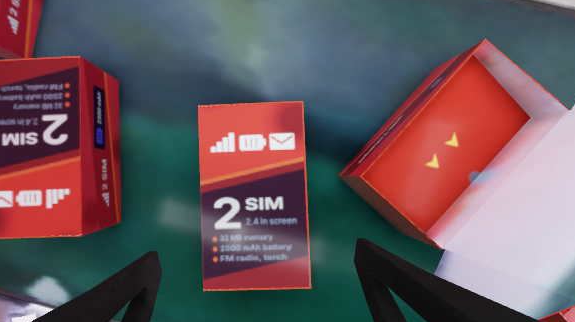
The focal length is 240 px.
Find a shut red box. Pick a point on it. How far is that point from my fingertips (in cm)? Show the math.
Where the fingertips would meet: at (256, 256), depth ≈ 10.9 cm
Shut red box: at (231, 147), depth ≈ 18.2 cm
Ahead = object depth − fingertip depth = 18.2 − 10.9 = 7.3 cm
Right of the fingertips ≈ -1.8 cm
Down from the fingertips ≈ -5.4 cm
Straight-line distance = √(ahead² + right² + down²) = √(7.3² + (-1.8)² + (-5.4)²) = 9.3 cm
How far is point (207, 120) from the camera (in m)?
0.18
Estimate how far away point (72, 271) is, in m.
0.24
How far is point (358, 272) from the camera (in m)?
0.10
